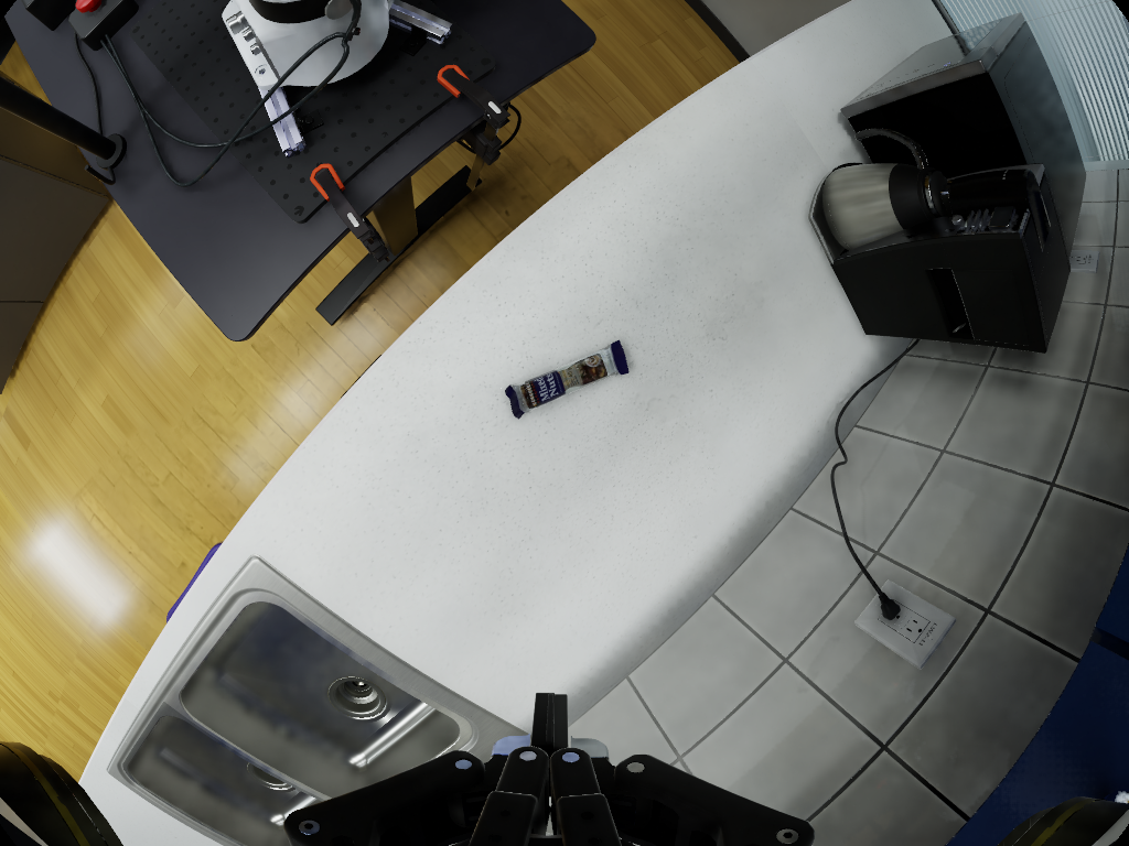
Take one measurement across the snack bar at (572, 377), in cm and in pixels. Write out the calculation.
Physical size ~ 15.9 cm
Edge pixels: (510, 403), (625, 355)
Size in the image = sqrt((625 - 510)**2 + (403 - 355)**2) = 125 px
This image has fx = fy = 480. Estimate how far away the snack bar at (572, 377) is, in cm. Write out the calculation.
Distance = focal length * physical size / size in the image = 480 * 15.9 / 125 = 61.1 cm
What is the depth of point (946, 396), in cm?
63.5
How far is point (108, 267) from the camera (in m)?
0.999
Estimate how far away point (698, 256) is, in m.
0.622
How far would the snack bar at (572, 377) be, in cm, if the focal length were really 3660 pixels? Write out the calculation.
Distance = focal length * physical size / size in the image = 3660 * 15.9 / 125 = 465.6 cm
